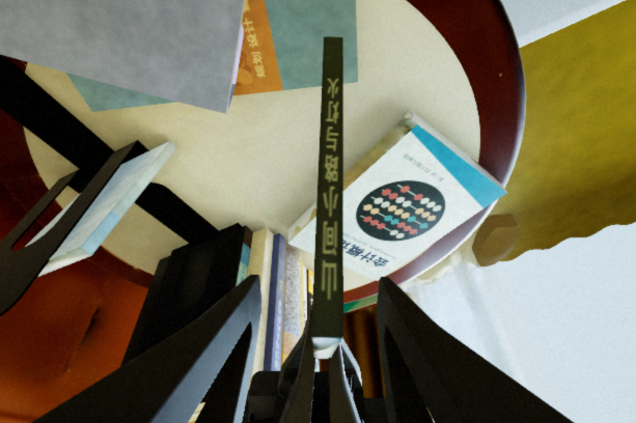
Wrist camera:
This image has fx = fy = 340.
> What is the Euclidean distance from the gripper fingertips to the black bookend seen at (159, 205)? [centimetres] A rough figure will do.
roughly 37 centimetres
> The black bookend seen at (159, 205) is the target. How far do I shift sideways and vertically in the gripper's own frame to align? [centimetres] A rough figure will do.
21 centimetres left, 12 centimetres down.
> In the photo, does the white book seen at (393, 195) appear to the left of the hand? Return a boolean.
false
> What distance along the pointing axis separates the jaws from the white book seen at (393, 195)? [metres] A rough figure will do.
Roughly 0.27 metres.
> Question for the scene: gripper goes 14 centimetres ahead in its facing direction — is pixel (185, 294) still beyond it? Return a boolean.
true
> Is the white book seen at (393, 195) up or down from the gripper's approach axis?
Down.
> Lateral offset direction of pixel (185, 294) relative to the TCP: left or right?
left
